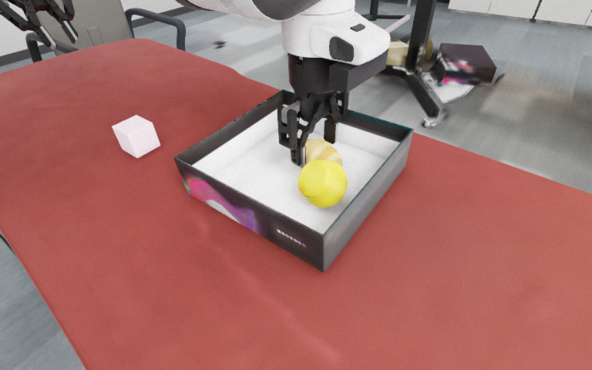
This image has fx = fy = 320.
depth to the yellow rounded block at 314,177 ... 17.2 in.
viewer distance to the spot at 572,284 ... 14.5 in.
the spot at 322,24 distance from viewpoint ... 14.0 in.
